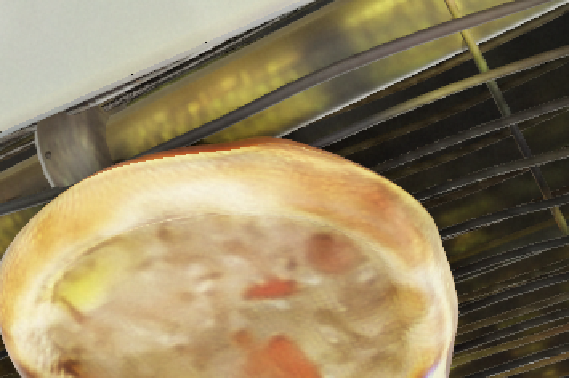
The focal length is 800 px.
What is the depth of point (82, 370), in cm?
18.7
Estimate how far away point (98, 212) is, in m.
0.156
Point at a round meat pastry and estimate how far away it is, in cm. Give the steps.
Position in the image: (271, 333)
Opposite edges: (6, 349), (453, 284)
Span in pixels = √((453 − 6)² + (349 − 284)²) = 452 px
Physical span ≈ 9.9 cm
Distance from the camera = focal length × physical span ÷ span in pixels = 800 × 9.9 ÷ 452 = 17.5 cm
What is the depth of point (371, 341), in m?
0.180
